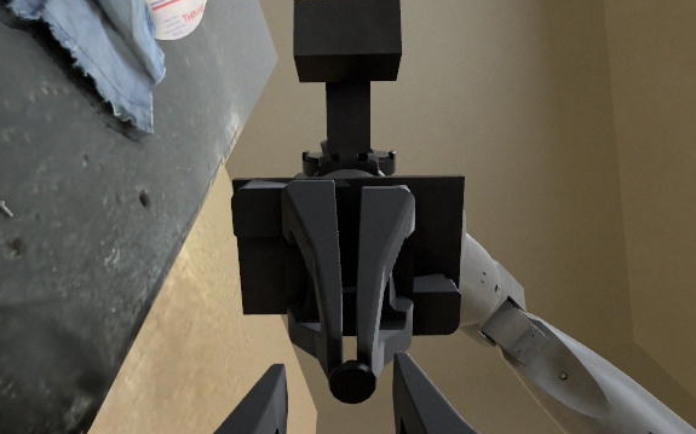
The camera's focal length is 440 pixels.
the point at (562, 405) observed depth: 22.6 in
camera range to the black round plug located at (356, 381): 4.1 in
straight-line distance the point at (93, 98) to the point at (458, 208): 11.9 in
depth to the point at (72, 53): 12.5 in
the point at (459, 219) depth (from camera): 7.8 in
